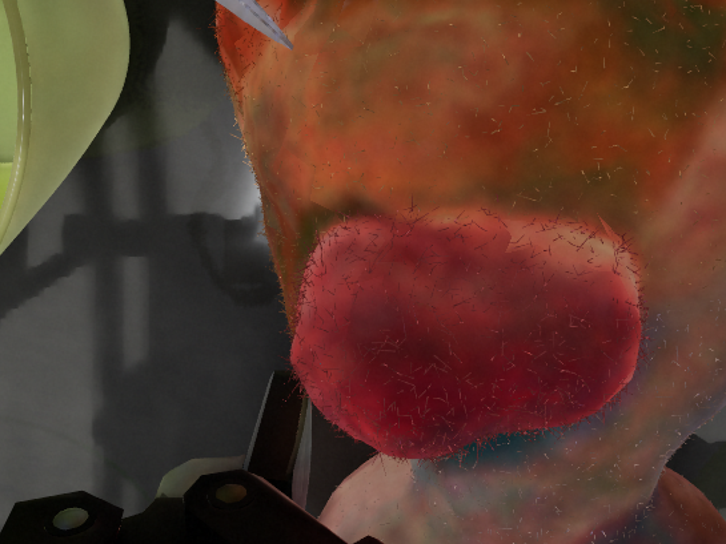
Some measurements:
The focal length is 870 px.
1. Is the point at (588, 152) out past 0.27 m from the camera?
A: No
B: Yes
A
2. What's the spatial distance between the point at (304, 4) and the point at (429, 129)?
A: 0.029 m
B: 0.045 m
A
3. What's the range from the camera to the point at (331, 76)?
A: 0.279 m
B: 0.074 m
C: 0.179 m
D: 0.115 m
D
